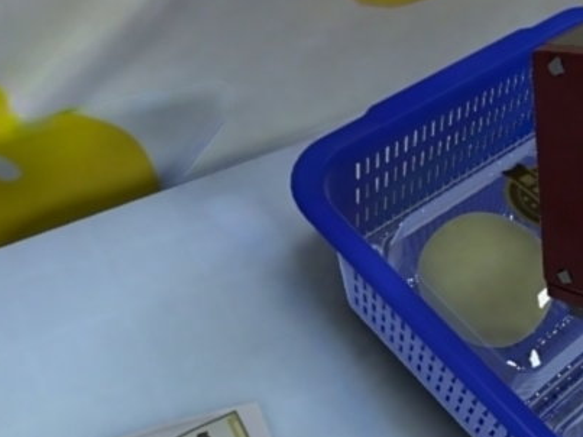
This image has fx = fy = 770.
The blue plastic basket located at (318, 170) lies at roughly 0.377 m from the camera.
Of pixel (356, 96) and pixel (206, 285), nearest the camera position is pixel (206, 285).
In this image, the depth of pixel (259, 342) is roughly 0.440 m.
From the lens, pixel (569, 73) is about 0.207 m away.
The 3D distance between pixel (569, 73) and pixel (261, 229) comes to 0.300 m.
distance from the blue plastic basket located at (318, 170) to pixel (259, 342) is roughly 0.118 m
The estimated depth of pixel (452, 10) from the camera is 0.512 m.
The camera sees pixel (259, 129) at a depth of 0.511 m.
